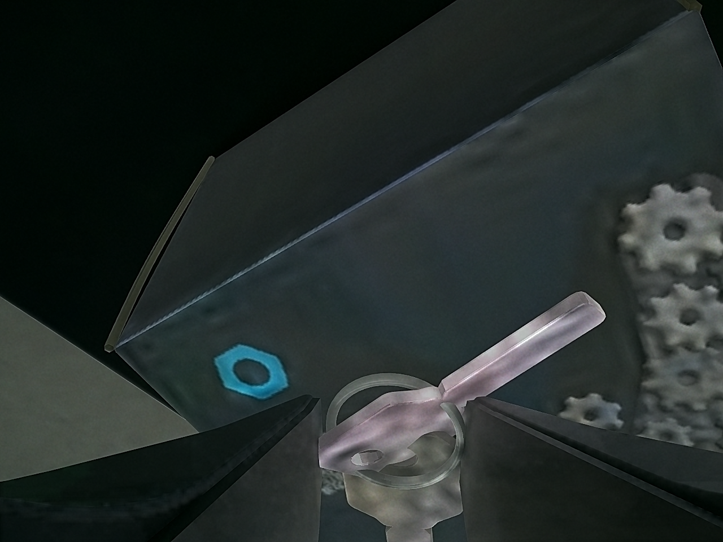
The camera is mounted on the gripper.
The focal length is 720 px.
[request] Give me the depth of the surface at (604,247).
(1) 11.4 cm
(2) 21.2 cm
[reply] 1
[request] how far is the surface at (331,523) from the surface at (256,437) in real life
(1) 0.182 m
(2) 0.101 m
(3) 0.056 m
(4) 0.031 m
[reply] 2
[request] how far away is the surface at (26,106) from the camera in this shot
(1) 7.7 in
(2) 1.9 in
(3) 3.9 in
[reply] 1
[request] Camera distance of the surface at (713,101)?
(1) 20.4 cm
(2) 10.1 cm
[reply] 2
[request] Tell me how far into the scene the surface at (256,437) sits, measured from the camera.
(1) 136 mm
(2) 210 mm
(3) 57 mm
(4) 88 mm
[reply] 3
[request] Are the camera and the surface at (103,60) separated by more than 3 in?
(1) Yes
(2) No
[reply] 1
